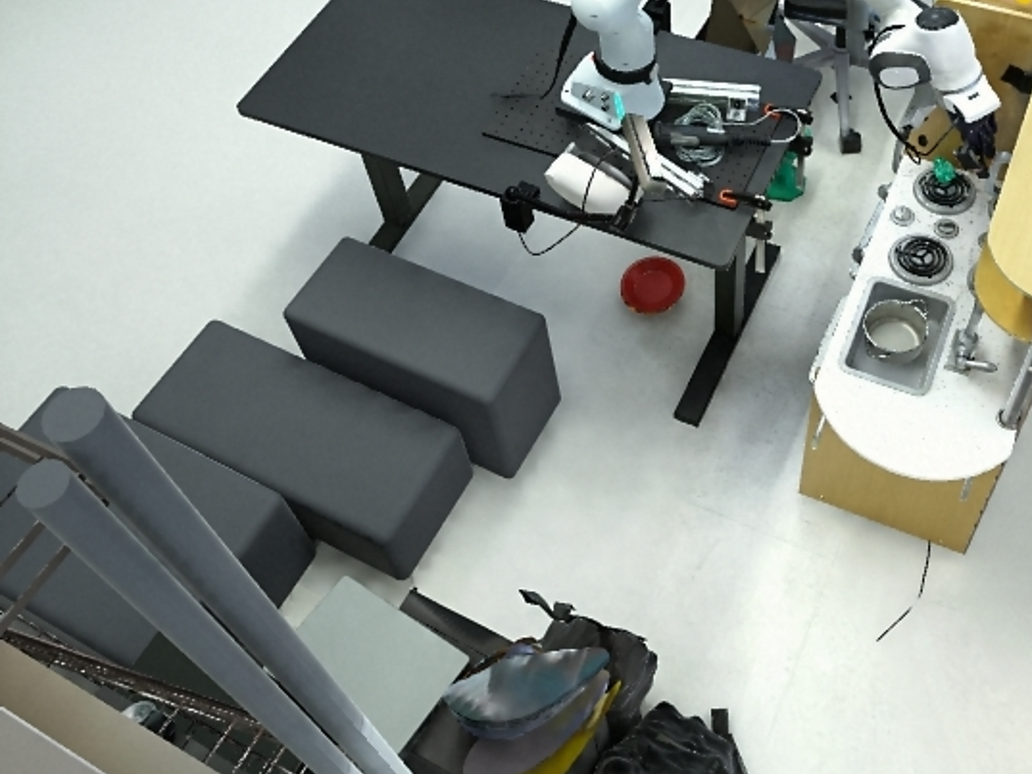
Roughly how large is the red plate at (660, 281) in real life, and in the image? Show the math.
True span ~ 16.9 cm
Edges: (631, 305), (674, 262)
Span in the image = sqrt((674 - 631)**2 + (305 - 262)**2) = 61 px
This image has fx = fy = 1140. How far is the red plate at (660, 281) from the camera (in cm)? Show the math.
Distance from the camera = focal length * true span / span in the image = 1140 * 16.9 / 61 = 315.8 cm
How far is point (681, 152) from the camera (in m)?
2.420
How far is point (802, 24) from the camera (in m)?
3.568
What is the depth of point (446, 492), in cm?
266.3
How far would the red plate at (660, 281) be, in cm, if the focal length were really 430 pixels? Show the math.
Distance from the camera = focal length * true span / span in the image = 430 * 16.9 / 61 = 119.1 cm
